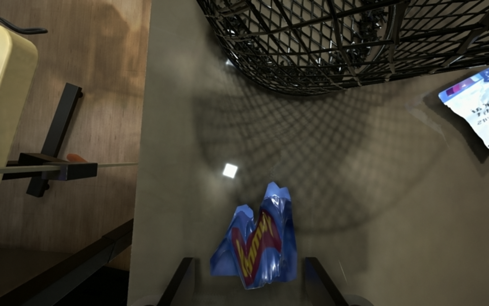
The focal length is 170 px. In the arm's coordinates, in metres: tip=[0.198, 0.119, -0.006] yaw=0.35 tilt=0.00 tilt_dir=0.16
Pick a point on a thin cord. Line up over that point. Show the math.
Thin cord: at (43, 30)
Where the gripper would land: (249, 260)
Offset right in the picture ≈ -0.258 m
Offset up in the picture ≈ 0.234 m
Picture right, in the arm's axes = (cos(yaw), sin(yaw)) = (cos(0.35), sin(0.35)) = (0.939, 0.343)
Picture up, in the arm's axes = (-sin(yaw), cos(yaw)) = (-0.343, 0.939)
Move = offset right × picture right + offset up × picture up = -0.258 × (0.939, 0.343) + 0.234 × (-0.343, 0.939) = (-0.323, 0.131) m
Goal = tip + move = (0.198, 0.119) + (-0.323, 0.131) = (-0.125, 0.250) m
Distance to move = √((-0.323)² + 0.131²) = 0.349 m
Lined up before the move (within 0.02 m)? 0.349 ≥ 0.02, so no
